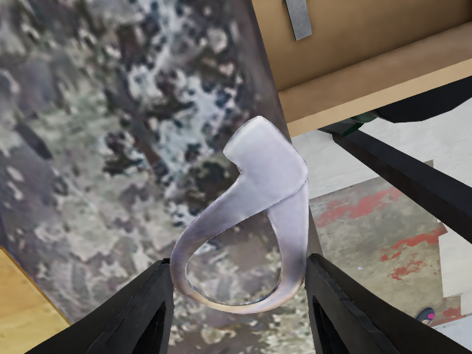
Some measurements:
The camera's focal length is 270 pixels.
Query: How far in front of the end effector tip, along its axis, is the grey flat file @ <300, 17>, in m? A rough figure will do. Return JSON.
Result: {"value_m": 0.20}
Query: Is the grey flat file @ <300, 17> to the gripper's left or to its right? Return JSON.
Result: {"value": "right"}
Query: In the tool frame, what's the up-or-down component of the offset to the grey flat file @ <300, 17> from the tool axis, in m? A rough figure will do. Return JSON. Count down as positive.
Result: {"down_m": -0.10}
